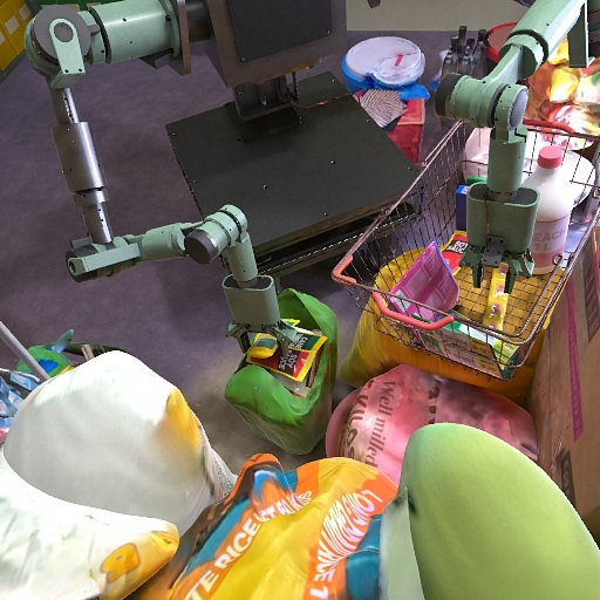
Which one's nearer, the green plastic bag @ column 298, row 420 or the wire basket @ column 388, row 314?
wire basket

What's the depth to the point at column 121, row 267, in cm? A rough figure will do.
107

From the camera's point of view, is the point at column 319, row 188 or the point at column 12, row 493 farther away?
point at column 319, row 188

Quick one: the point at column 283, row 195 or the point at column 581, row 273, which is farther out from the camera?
point at column 283, row 195

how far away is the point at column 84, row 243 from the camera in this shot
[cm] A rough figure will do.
103

